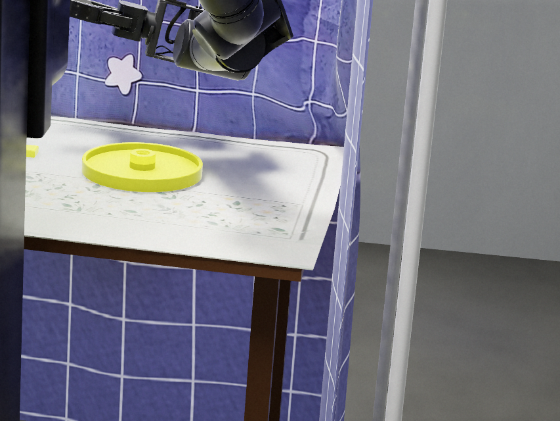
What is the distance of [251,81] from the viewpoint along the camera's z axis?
2.86 meters

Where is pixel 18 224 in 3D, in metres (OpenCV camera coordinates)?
(-0.341, 0.018, 2.159)

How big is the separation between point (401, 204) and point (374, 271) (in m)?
1.40

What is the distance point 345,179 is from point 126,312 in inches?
35.74

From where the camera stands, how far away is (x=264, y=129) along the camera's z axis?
290.2 centimetres

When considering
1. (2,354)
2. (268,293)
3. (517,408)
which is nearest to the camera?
(2,354)

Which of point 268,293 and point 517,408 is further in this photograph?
point 517,408

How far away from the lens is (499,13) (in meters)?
4.37

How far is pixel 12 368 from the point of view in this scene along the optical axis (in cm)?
221.4

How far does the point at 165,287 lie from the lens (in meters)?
3.02

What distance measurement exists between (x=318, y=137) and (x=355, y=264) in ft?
0.75

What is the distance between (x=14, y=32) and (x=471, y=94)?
2.56 metres

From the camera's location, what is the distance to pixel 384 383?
3.13 m

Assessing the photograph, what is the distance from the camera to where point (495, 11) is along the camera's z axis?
4369 millimetres

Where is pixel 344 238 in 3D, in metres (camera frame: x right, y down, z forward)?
(0.086, 0.038, 2.231)

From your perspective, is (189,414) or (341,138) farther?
(189,414)

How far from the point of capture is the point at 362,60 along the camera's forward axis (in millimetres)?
2137
